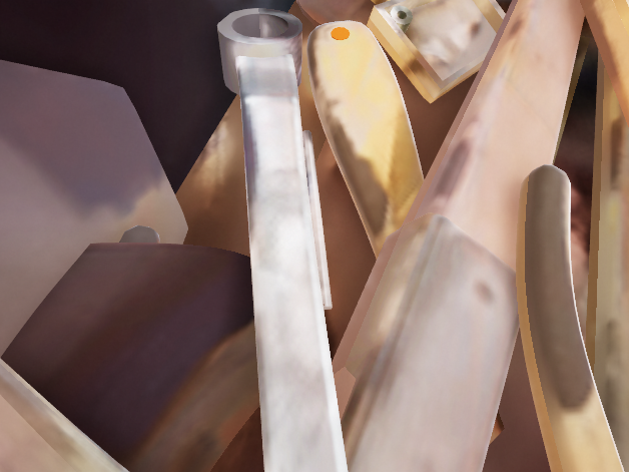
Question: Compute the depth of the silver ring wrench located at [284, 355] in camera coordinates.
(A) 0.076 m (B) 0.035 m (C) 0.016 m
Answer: (A)

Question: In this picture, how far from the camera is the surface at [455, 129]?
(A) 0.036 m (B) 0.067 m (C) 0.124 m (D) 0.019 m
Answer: (C)

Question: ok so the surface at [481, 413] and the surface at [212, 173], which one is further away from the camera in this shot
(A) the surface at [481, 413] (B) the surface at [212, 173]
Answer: (B)

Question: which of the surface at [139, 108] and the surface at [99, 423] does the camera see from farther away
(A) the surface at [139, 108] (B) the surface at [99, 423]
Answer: (A)

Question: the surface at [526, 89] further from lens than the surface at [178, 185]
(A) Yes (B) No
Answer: (B)

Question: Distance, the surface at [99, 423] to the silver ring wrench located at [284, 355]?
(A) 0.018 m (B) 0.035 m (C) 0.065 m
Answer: (B)

